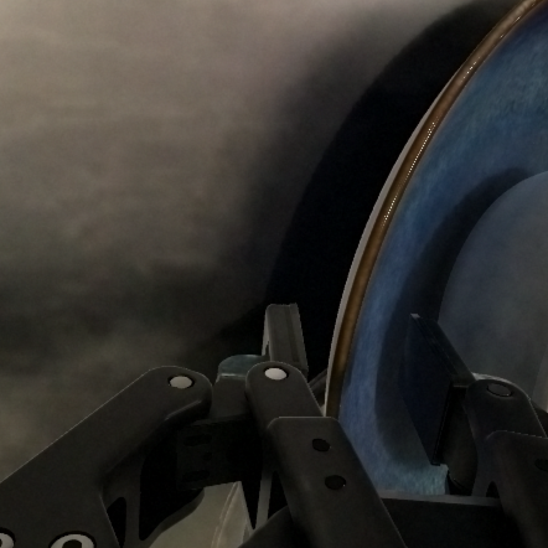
1. The spot at pixel (322, 368) is how far from the spot at pixel (155, 324)? Use cm. Answer in JSON.
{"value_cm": 7.4}
2. The spot at pixel (492, 179) is how far from the spot at pixel (124, 429)? Use cm. Answer in JSON.
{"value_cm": 16.8}
3. The spot at pixel (503, 513) is how far from the spot at pixel (238, 310)? Use cm. Answer in JSON.
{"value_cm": 8.5}
4. Identify whichever of the spot at pixel (50, 56) and the spot at pixel (238, 310) lies farther from the camera. Answer in JSON.
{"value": "spot at pixel (238, 310)"}
5. Depth to the spot at pixel (503, 513), please. Use cm. Answer in JSON.
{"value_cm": 9.4}
6. Of the two, the spot at pixel (322, 368) and the spot at pixel (124, 429), which is closest to the camera? Answer in JSON.
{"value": "spot at pixel (124, 429)"}
7. hey which is further back, the spot at pixel (155, 324) or the spot at pixel (492, 179)
Answer in JSON.
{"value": "spot at pixel (492, 179)"}
